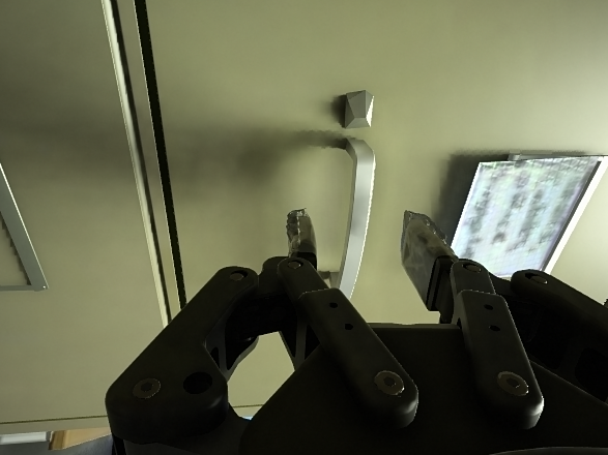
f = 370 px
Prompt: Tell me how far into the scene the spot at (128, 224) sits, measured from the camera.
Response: 0.198 m

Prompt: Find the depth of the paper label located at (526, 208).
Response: 0.216 m

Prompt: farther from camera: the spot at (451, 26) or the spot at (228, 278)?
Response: The spot at (451, 26)

